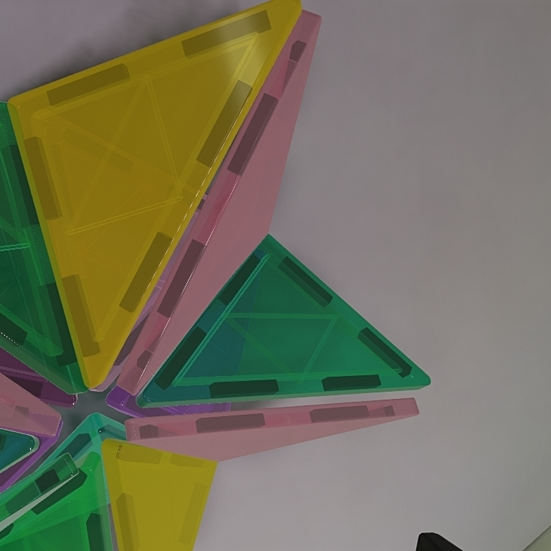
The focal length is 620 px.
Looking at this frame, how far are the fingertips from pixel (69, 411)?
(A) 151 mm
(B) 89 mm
B
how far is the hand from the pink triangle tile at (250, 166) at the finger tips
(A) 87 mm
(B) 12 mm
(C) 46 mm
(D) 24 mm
A
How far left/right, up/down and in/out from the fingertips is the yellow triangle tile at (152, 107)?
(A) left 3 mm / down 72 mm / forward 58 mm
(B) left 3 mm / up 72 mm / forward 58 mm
B
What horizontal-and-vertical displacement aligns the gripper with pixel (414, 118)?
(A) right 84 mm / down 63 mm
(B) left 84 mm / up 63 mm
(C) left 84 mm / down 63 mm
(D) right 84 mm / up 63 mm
D
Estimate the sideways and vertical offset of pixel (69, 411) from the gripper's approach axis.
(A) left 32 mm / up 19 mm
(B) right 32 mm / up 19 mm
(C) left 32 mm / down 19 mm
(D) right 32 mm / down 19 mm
C
